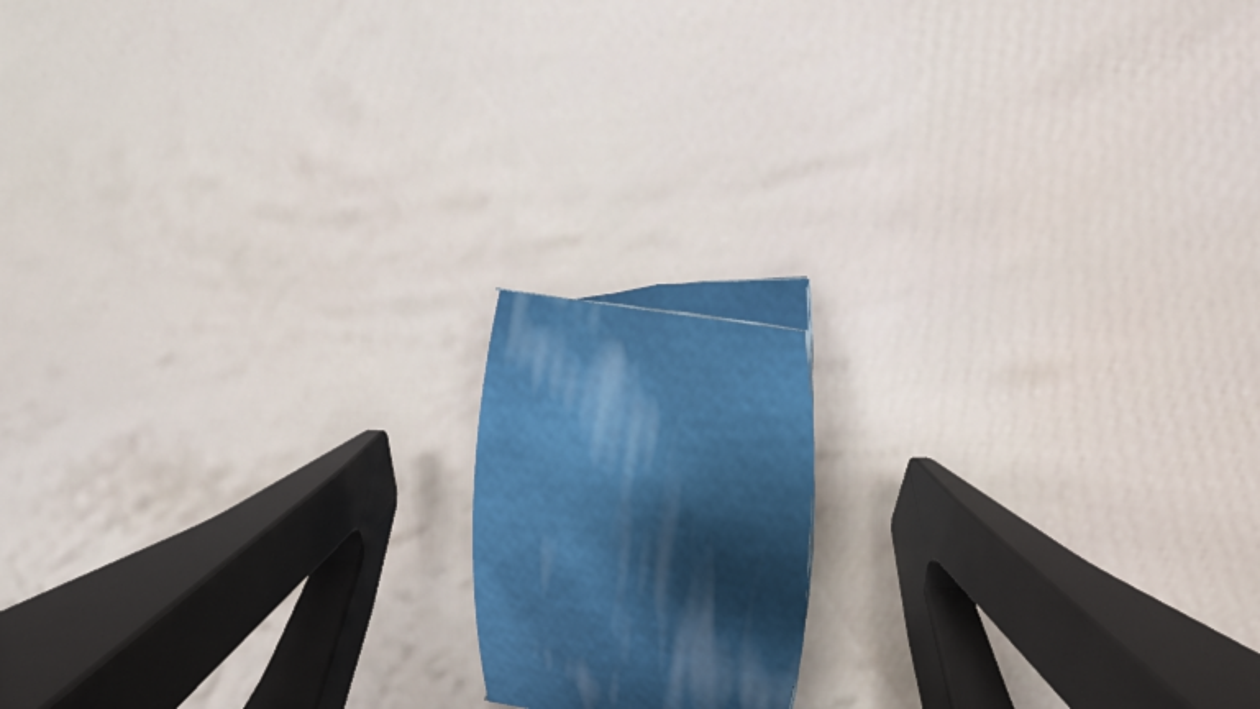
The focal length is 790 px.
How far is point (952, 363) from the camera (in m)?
0.132
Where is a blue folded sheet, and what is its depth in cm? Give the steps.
Pixel: (665, 478)
Endpoints: (474, 492), (815, 492)
Span in pixels = 815 - 474 = 341 px
Actual span: about 5.4 cm
Distance = focal length * actual span / span in pixels = 790 * 5.4 / 341 = 12.5 cm
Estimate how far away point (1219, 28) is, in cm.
12.4
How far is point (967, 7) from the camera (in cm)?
12.4
